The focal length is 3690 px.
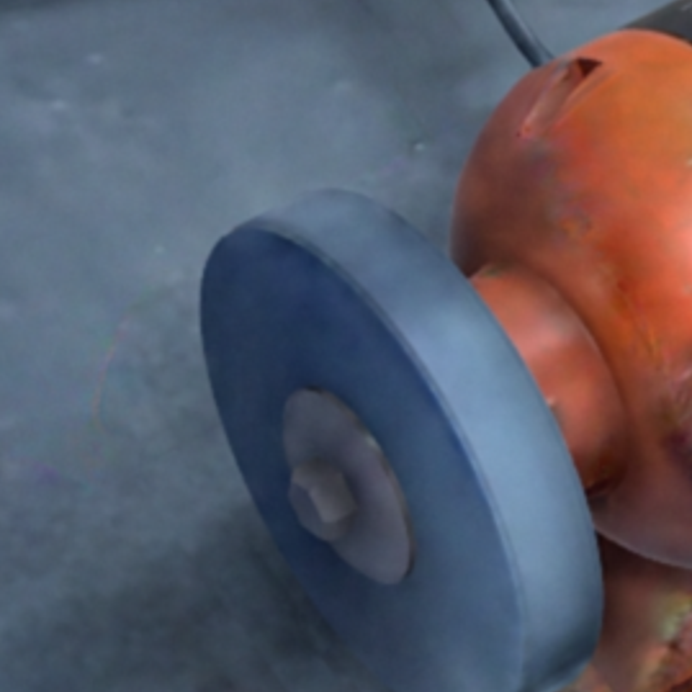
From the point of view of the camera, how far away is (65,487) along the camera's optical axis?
1.035 metres

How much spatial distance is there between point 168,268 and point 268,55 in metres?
0.085

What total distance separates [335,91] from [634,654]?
0.216 m

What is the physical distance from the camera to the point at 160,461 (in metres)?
1.043

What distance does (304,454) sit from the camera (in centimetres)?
90.8

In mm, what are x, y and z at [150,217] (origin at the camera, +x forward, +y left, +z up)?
(1087, 58, 38)

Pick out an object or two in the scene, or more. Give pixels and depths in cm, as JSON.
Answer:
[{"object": "orange bench grinder", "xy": [675, 237], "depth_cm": 87.9}]

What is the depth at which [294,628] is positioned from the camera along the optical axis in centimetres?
102.0

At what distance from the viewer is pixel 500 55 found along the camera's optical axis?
113.5cm

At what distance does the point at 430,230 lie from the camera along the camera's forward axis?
43.20 inches

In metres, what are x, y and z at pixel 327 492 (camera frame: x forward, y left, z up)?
(0.892, 0.004, -0.035)

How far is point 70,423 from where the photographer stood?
1.047 m

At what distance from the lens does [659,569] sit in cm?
99.3

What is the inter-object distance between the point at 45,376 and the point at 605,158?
0.226 meters

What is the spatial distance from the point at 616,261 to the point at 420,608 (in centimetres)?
9.8
